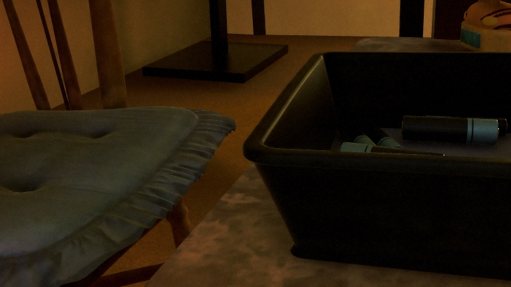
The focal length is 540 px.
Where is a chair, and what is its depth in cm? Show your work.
Pixel: (108, 62)
Edges: (95, 55), (121, 52)
Span in the image = √((121 − 95)² + (55 − 52)²) = 26 px
Physical span ≈ 3.8 cm
Distance from the camera = focal length × physical span / span in the image = 540 × 3.8 / 26 = 78.9 cm
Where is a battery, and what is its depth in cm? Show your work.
Pixel: (420, 124)
Edges: (401, 127), (498, 132)
Span in the image = √((498 − 401)² + (132 − 127)²) = 97 px
Physical span ≈ 5.0 cm
Distance from the camera = focal length × physical span / span in the image = 540 × 5.0 / 97 = 27.8 cm
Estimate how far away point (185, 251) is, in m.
0.23
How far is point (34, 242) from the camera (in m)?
0.45
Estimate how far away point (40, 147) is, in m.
0.66
